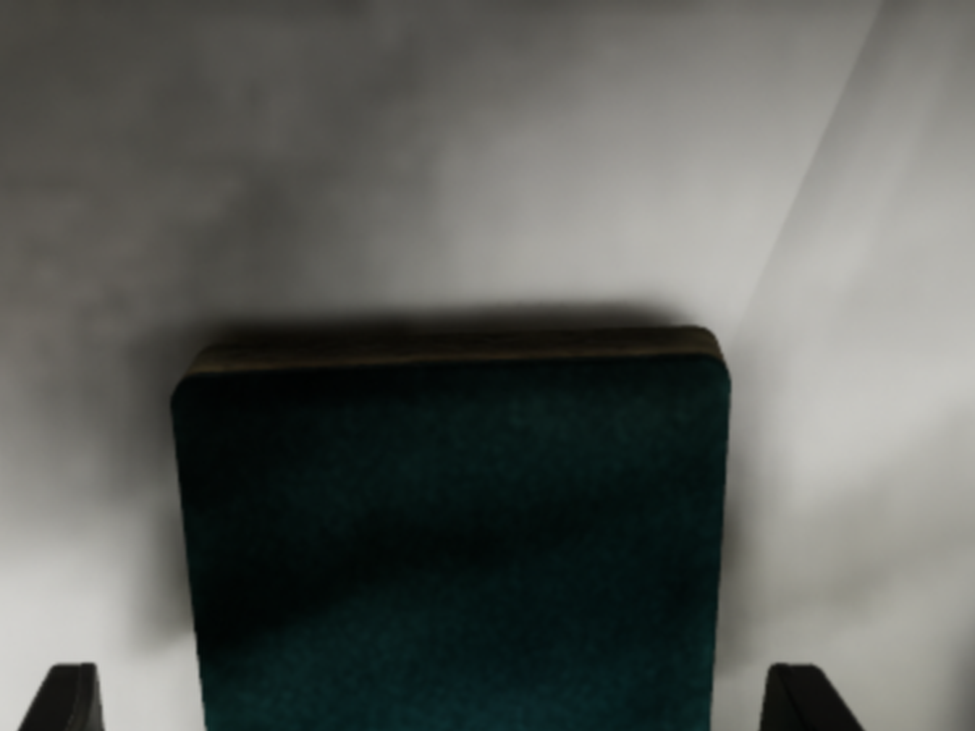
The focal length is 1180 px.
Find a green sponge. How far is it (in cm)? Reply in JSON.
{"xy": [457, 677], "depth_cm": 15.8}
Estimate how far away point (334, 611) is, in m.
0.155
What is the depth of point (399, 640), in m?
0.156
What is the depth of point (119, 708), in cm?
18.1
